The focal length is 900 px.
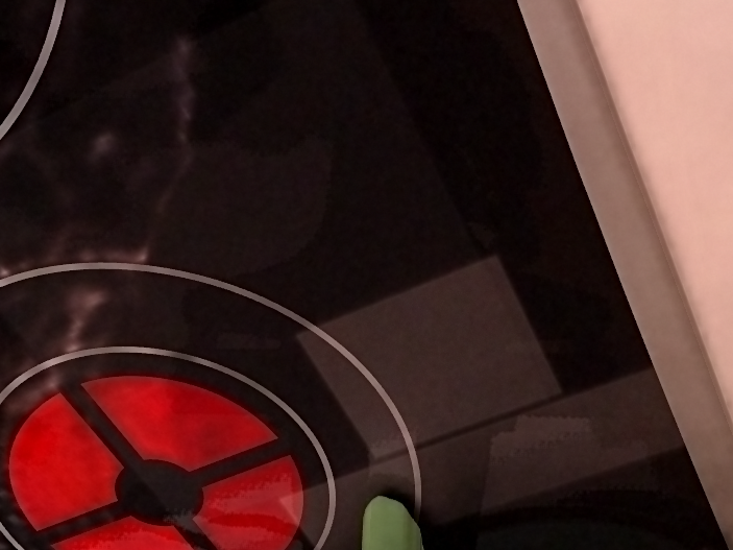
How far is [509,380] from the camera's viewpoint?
0.140m

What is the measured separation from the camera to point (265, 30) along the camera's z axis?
114mm

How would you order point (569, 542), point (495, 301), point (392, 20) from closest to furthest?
point (392, 20)
point (495, 301)
point (569, 542)

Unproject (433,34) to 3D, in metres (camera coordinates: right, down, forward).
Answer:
(0.008, -0.030, 0.113)

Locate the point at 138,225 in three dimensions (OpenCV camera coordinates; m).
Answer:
(-0.032, -0.007, 0.129)

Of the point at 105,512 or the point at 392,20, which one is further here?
the point at 105,512

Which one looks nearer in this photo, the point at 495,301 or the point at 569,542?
the point at 495,301

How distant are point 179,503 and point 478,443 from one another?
0.053 metres

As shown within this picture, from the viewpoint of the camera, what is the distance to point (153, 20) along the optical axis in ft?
0.374

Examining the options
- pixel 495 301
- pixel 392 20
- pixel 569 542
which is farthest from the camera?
pixel 569 542

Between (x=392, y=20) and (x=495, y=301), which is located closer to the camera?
(x=392, y=20)

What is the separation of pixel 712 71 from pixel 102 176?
0.272 ft

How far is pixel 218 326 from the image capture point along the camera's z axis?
13.7 cm

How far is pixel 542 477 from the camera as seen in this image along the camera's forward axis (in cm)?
15.0

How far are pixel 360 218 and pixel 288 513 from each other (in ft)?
0.195

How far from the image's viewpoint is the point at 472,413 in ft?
0.472

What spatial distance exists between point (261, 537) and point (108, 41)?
3.52 inches

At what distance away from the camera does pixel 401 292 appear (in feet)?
0.435

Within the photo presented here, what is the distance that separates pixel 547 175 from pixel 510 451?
50 mm

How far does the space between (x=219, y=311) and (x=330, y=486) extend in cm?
3.9

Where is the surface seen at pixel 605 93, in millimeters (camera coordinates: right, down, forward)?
(31, -24, 117)

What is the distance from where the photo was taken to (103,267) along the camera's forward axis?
13.2cm

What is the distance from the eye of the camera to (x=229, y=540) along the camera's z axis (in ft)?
0.527
